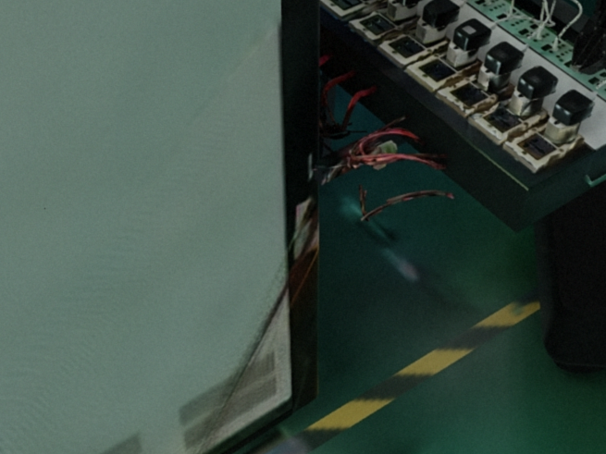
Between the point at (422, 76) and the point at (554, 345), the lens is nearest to the point at (422, 76).
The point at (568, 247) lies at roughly 2.08 m from the camera.
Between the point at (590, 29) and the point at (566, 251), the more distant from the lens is the point at (566, 251).
